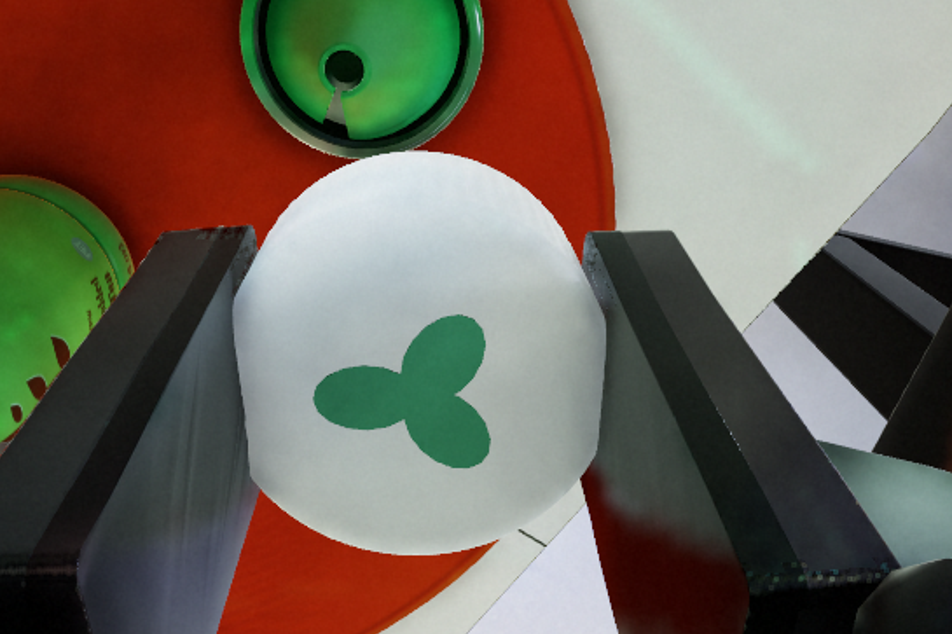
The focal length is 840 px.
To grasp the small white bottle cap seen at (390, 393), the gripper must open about 2.7 centimeters.
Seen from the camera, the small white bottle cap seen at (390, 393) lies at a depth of 6.2 centimeters.
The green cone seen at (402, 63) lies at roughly 20.3 centimeters from the camera.
